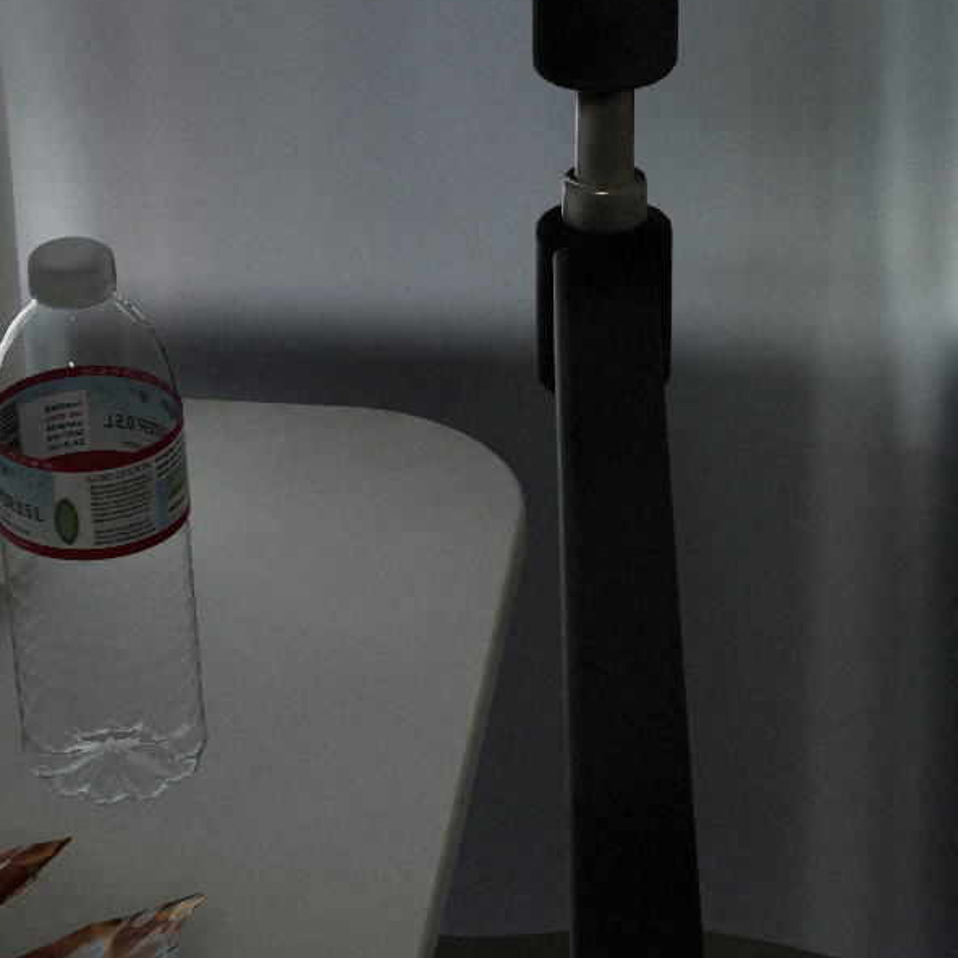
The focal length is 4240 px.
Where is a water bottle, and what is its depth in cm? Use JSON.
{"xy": [86, 589], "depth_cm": 137.2}
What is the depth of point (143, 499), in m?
1.360
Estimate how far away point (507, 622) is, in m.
1.530
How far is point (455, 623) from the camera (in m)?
1.509
